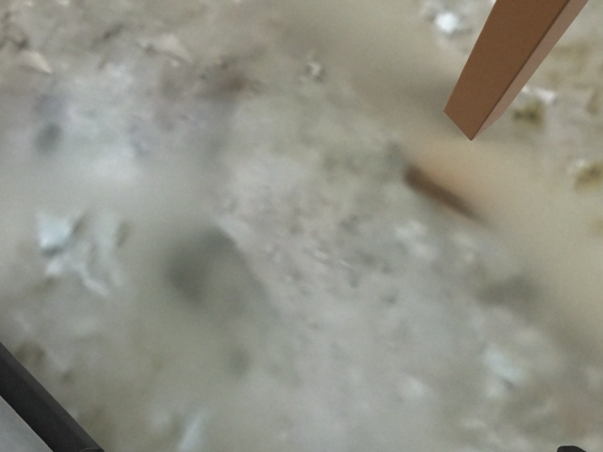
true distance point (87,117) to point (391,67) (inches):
14.3
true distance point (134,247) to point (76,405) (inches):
7.2
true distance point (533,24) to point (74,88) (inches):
21.4
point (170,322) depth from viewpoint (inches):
30.7
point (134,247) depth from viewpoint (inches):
31.3
